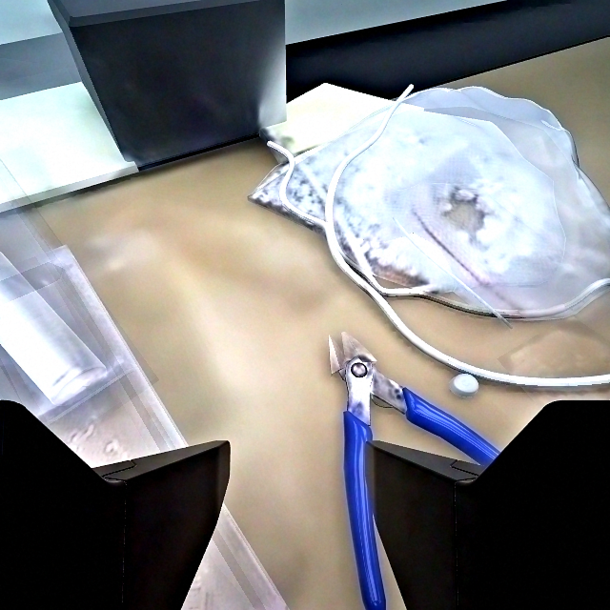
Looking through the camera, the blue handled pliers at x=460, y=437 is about 7.4 inches away.
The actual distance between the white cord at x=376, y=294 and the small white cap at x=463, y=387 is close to 3.1 inches.
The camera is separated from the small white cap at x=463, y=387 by 8.3 inches.
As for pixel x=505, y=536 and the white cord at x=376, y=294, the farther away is the white cord at x=376, y=294.
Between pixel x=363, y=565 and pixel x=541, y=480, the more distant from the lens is pixel x=363, y=565.
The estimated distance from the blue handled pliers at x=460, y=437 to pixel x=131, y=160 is 13.4 inches.
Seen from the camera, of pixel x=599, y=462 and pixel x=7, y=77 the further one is pixel x=7, y=77.
